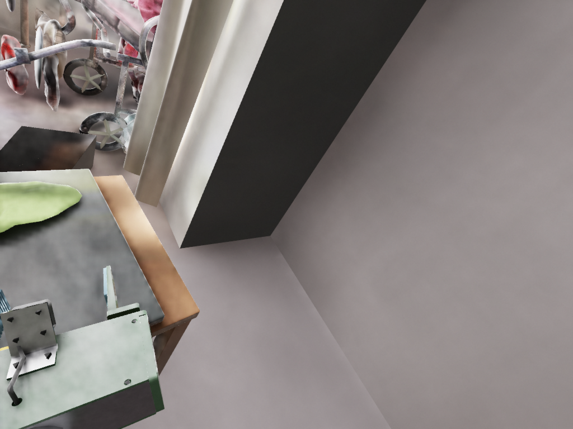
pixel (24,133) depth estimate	979 mm
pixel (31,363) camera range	218 mm
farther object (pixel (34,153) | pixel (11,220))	pixel (34,153)
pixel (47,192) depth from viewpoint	561 mm
